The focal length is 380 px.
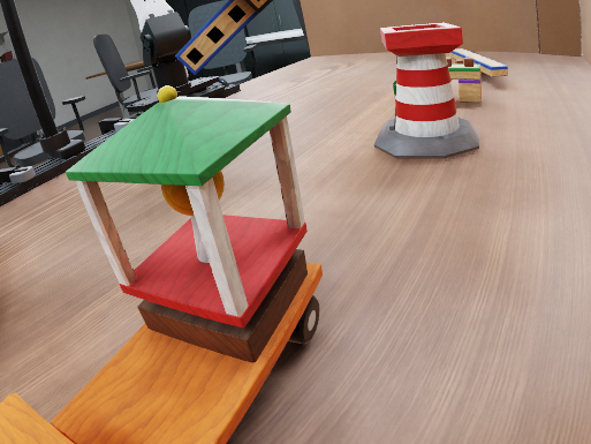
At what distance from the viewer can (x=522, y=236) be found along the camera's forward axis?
0.718 ft

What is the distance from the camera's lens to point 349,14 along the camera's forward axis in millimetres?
952

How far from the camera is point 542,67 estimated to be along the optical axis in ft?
1.986

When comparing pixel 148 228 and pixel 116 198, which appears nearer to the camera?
pixel 148 228

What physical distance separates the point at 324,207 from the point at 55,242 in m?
0.250

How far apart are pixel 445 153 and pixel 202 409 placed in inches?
11.74

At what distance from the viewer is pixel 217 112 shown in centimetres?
11.8

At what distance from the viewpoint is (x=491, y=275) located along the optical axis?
0.649ft

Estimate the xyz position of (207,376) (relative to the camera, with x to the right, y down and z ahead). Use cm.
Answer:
(-3.1, 5.9, 13.2)

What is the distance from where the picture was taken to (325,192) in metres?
0.316

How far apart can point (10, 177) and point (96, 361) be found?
16.87 inches

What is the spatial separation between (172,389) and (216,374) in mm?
18

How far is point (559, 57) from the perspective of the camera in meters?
0.681

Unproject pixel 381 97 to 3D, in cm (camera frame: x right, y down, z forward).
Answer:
(13.7, -18.7, 55.0)

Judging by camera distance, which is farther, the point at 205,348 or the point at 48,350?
the point at 48,350

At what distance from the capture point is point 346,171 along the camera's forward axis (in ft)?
1.131

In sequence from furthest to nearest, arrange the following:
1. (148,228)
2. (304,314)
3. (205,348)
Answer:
(148,228) > (304,314) > (205,348)
